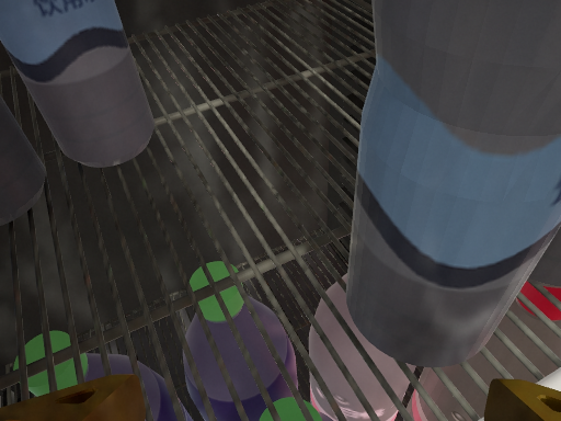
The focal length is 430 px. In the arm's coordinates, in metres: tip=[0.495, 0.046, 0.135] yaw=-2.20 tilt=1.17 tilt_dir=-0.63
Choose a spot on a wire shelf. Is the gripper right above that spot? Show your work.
Wire shelf: at (215, 288)
Going straight down, the gripper lands: below the picture
Error right in the picture ≈ -0.041 m
Error up in the picture ≈ 0.068 m
Picture right, in the arm's axes = (cos(yaw), sin(yaw)) = (cos(-2.20), sin(-2.20)) = (-0.589, -0.808)
Picture up, in the arm's axes = (-sin(yaw), cos(yaw)) = (0.808, -0.589)
Move = error right × picture right + error up × picture up = -0.041 × (-0.589, -0.808) + 0.068 × (0.808, -0.589) = (0.079, -0.007) m
New position = tip + move = (0.495, 0.046) + (0.079, -0.007) = (0.574, 0.039) m
Distance to move = √(0.079² + (-0.007)²) = 0.079 m
Lined up (within 0.02 m)? 0.079 ≥ 0.02, so no
